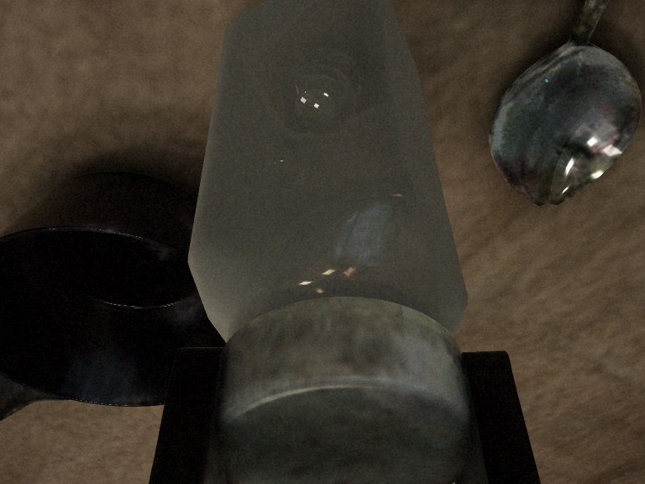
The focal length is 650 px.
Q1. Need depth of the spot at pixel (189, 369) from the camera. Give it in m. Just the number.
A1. 0.095

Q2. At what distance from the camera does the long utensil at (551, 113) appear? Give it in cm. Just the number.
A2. 18.2

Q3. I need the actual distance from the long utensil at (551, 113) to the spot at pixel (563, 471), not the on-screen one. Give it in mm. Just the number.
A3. 241

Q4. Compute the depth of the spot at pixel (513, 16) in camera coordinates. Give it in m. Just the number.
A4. 0.164

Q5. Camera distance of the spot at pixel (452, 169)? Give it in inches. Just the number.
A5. 7.9

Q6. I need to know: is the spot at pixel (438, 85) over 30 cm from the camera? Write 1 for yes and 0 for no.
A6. 0

